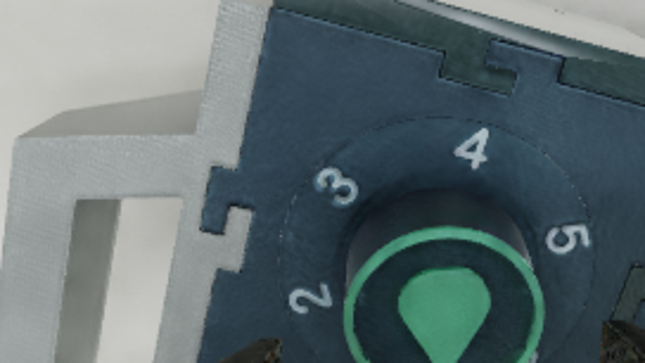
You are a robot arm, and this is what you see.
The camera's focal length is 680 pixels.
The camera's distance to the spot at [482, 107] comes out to 143 millimeters.
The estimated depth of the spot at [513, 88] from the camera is 140 millimeters.
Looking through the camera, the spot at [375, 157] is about 150 millimeters away.
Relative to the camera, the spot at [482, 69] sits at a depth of 138 millimeters.
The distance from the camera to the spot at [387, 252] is 135 millimeters.
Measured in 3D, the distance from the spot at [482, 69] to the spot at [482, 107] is 9 millimeters.
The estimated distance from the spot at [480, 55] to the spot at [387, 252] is 45 millimeters.
